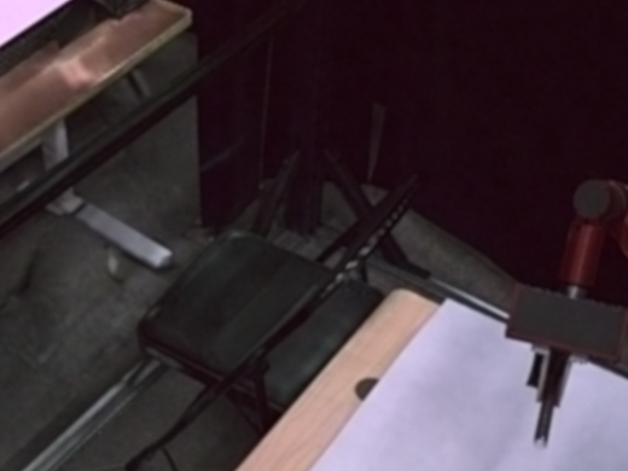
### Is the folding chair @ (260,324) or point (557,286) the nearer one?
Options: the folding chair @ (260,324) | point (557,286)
the folding chair @ (260,324)

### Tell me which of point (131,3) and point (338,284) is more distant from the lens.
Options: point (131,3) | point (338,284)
point (131,3)

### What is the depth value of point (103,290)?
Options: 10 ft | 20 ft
10 ft

